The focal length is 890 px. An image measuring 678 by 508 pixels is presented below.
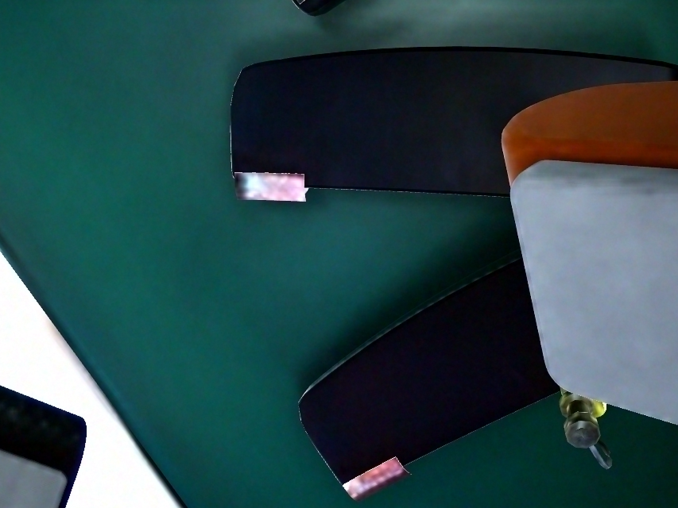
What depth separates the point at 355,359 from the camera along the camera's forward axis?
41.6 centimetres

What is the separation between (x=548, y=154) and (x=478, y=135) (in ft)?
0.974

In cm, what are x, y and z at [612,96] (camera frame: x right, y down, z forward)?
(2.5, -1.4, 8.1)

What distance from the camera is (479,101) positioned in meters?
0.364

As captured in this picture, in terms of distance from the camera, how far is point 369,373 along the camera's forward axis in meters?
0.415

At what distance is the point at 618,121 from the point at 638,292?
0.049ft

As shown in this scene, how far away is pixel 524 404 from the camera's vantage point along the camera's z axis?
0.396 meters

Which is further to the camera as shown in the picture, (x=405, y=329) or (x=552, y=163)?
(x=405, y=329)

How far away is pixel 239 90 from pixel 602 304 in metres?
0.330

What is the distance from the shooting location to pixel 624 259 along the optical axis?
70 mm

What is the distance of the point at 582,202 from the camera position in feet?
0.231

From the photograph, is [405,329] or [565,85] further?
[405,329]

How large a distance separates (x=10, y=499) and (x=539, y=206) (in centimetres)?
6.0

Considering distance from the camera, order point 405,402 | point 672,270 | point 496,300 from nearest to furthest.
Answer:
point 672,270 < point 496,300 < point 405,402

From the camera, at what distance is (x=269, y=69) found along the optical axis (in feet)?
1.261

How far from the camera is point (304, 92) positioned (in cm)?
38.3

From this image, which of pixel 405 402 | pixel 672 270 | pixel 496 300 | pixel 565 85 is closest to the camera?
pixel 672 270

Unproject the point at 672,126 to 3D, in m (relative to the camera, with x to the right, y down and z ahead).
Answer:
(0.026, -0.010, 0.071)

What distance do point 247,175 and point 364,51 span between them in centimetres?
7.4

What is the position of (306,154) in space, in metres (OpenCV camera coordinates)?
(-0.014, -0.043, 0.387)

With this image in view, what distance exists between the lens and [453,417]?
408 millimetres

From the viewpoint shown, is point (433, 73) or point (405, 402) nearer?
point (433, 73)

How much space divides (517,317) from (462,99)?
3.81 inches
